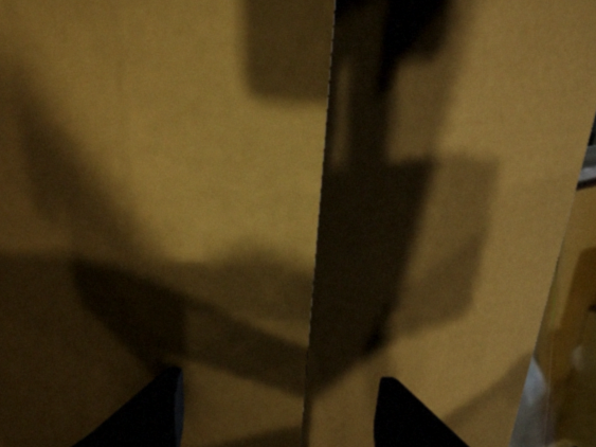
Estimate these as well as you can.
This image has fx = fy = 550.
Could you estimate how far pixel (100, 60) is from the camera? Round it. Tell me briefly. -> The distance between the lens and pixel (100, 60) is 0.09 m.
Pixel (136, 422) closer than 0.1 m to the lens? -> yep
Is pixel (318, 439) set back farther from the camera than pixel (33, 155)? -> yep
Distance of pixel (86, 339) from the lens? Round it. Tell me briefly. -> In this image, the depth of pixel (86, 339) is roughly 0.11 m.
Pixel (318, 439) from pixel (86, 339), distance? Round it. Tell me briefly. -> The actual distance between pixel (318, 439) and pixel (86, 339) is close to 0.12 m.
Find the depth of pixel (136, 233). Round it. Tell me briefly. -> The camera is separated from pixel (136, 233) by 0.10 m.
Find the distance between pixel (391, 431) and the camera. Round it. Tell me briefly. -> Pixel (391, 431) has a depth from the camera of 0.10 m.
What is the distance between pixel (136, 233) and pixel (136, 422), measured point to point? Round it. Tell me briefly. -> As the crow flies, pixel (136, 233) to pixel (136, 422) is 0.03 m.
